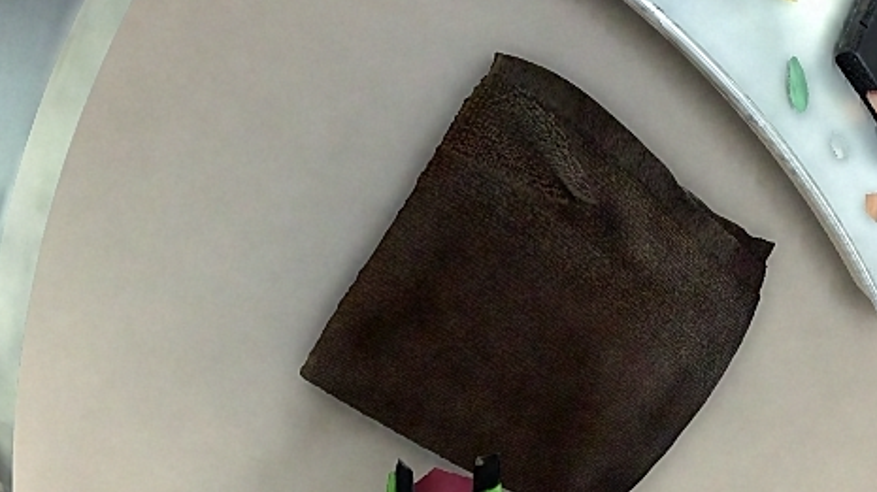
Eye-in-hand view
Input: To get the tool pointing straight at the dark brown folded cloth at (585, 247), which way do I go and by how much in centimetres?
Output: 5.6 cm right, 7.9 cm up.
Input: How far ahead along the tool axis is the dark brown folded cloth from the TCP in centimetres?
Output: 4.4 cm.
